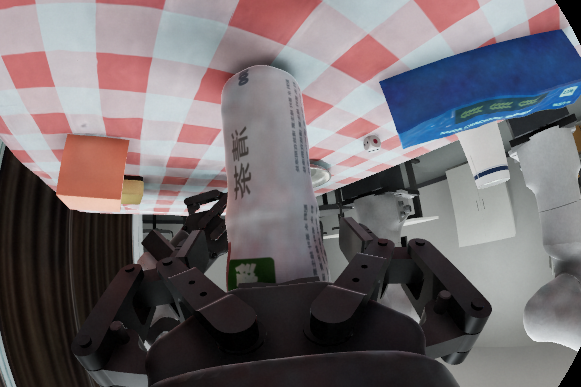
How far do the fingertips need to slide left or right to match up with the surface at column 387, row 98, in millimetres? Count right as positive.
95
Relative to the gripper, where exactly is the orange block: left/right, above/below, ahead/behind, in millimetres? Positive means right and up and forward.
[-182, 49, 65]
If I want the fingers aimed exactly at the surface at column 282, row 87, how do I shift them without going forward, in millimetres? Count right and up as positive.
[6, 94]
lateral delta fingertips to the surface at column 125, row 132
Give it in millimetres. Positive means right.
-148
Tell me the along-axis distance from the gripper's tips to the surface at column 125, row 132. Give it in millimetres.
82
How much more forward travel do the fingers need to be level with the surface at column 387, row 98, in millimetres?
37
